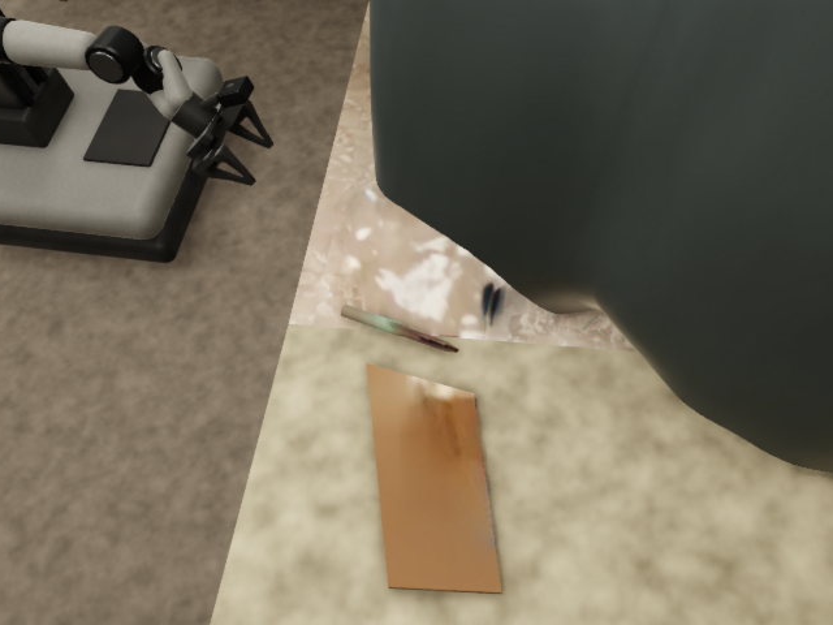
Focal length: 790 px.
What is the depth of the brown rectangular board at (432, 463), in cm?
70.8
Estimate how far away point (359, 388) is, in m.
0.754
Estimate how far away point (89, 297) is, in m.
1.731
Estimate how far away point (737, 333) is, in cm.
57.1
